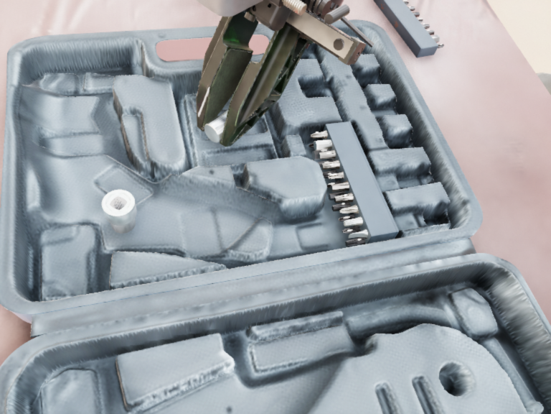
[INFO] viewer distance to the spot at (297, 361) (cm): 23.1
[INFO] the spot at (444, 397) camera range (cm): 22.0
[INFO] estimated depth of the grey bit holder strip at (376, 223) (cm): 26.3
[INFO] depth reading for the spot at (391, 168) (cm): 29.1
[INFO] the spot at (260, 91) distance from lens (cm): 25.9
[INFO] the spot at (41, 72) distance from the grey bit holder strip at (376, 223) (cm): 23.4
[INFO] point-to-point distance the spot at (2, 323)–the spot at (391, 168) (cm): 22.4
